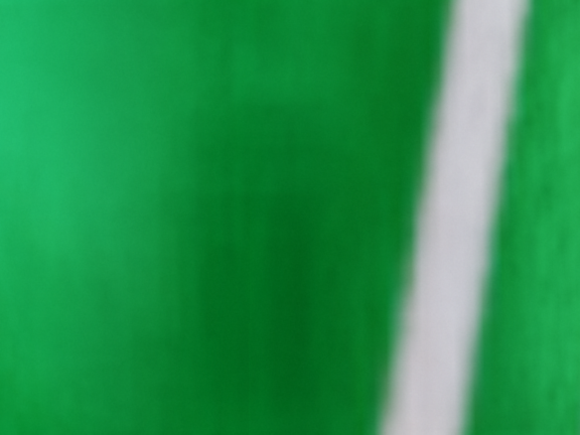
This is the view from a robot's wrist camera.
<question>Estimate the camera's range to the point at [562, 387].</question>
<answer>Approximately 33 mm.</answer>
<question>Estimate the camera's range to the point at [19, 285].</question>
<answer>Approximately 32 mm.</answer>
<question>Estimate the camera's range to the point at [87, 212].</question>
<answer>Approximately 32 mm.</answer>
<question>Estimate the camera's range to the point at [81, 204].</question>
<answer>Approximately 32 mm.</answer>
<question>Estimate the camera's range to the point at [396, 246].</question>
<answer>Approximately 32 mm.</answer>
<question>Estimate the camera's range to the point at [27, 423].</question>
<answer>Approximately 32 mm.</answer>
